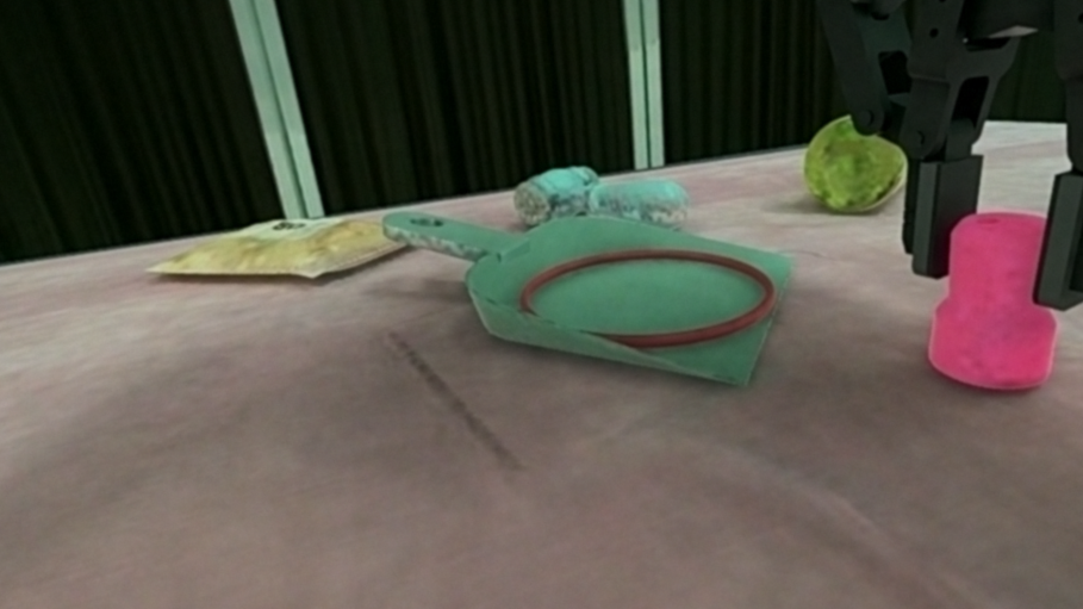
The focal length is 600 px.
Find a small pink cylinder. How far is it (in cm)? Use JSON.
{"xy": [991, 278], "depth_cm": 17.4}
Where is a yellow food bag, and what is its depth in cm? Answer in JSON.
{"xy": [353, 240], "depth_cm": 37.7}
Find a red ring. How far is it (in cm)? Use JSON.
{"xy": [727, 325], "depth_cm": 22.9}
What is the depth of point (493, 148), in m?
0.985
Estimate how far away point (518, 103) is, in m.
0.970
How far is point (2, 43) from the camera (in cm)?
83.5
